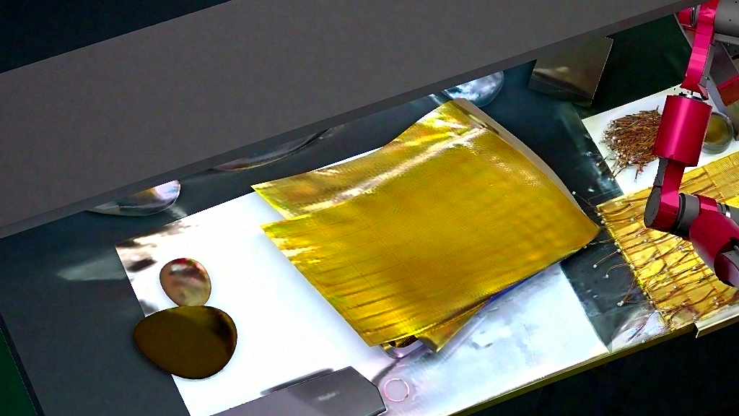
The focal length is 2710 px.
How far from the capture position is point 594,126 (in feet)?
14.878

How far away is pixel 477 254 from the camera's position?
14.214 feet

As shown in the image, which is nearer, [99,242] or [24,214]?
[24,214]

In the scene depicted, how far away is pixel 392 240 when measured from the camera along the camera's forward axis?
14.206 feet

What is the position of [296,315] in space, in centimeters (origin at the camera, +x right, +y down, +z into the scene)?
(-11.6, 17.0, 429.9)

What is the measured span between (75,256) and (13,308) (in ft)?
0.439

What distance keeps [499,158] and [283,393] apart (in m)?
0.551

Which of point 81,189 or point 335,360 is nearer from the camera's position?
point 81,189

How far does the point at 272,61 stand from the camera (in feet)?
11.509

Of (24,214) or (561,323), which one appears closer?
(24,214)

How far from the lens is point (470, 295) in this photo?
4293mm

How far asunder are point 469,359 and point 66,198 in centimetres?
109.0

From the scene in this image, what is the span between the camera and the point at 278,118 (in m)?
3.464

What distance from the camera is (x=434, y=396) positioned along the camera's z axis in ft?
13.945

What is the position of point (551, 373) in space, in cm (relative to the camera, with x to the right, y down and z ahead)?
(28.9, 26.2, 429.1)

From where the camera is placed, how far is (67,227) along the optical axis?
14.236ft

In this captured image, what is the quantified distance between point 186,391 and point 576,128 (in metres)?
0.821
